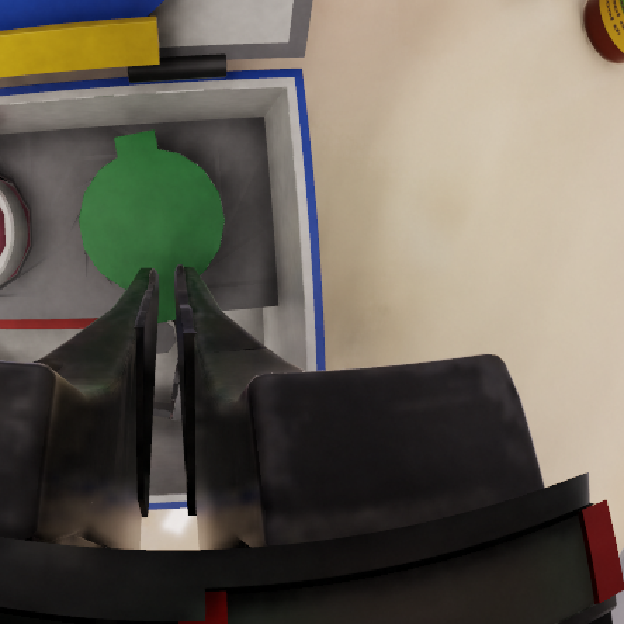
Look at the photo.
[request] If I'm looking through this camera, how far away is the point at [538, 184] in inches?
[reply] About 11.0 inches
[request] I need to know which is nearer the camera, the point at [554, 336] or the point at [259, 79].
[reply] The point at [259, 79]
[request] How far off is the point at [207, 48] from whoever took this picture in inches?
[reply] About 5.2 inches
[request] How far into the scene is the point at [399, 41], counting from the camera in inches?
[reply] About 9.7 inches
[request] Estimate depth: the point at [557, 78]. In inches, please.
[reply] About 10.9 inches
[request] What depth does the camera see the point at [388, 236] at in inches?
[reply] About 10.2 inches
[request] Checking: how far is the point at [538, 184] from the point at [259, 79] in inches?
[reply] About 8.0 inches
